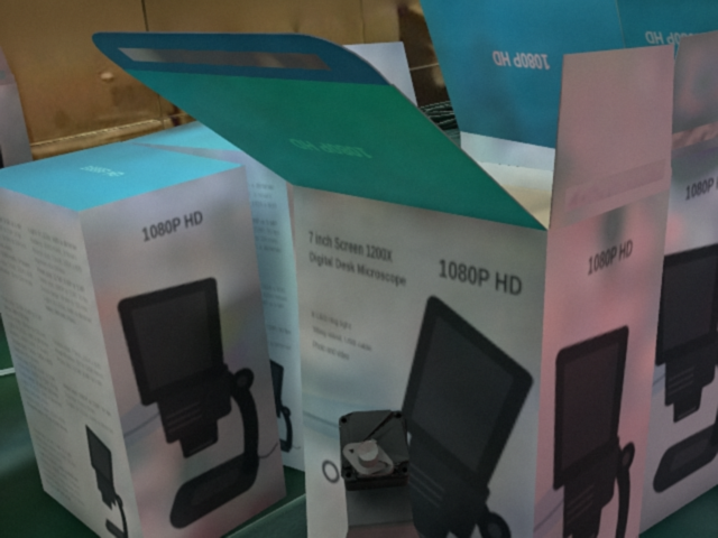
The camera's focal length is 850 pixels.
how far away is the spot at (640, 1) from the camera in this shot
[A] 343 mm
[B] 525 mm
B
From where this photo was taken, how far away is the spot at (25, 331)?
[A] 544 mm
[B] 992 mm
A
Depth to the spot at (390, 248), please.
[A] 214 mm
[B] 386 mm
B
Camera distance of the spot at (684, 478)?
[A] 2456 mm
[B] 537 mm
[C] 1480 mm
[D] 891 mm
B
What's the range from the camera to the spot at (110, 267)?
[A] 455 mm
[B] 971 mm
A
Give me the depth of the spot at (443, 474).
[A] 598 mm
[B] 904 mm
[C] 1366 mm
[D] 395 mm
D
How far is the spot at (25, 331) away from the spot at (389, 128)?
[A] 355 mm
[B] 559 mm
A
